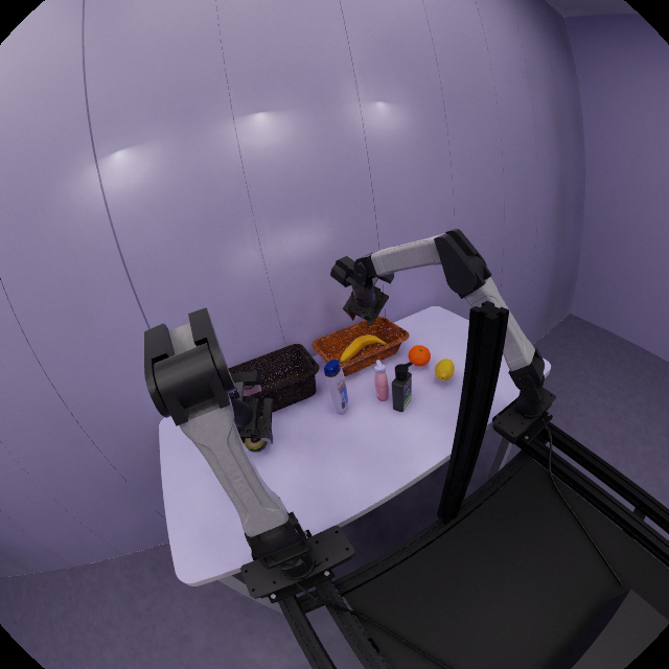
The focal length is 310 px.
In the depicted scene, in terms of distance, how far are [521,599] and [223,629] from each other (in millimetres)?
1168

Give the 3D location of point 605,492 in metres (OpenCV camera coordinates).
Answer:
(0.568, 0.331, 0.395)

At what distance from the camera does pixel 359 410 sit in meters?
0.83

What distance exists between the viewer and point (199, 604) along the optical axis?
0.86 metres

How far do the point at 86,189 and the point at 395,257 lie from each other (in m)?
0.82

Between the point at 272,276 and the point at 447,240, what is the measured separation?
0.55 meters

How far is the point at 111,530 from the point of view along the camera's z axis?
947 mm

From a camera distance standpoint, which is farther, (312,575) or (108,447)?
(108,447)

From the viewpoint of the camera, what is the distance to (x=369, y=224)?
99.5cm

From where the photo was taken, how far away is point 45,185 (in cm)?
47.5

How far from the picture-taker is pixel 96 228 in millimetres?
604

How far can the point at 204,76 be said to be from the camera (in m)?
0.56

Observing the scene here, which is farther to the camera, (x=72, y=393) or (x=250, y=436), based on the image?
(x=72, y=393)

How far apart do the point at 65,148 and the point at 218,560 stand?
3.480ft

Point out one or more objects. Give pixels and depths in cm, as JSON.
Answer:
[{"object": "yellow banana", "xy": [374, 340], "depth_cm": 106.9}]

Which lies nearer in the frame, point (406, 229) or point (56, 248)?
point (56, 248)

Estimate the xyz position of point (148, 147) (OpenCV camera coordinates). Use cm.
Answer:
(-48.6, -48.8, 59.0)

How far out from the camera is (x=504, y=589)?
13.31 inches
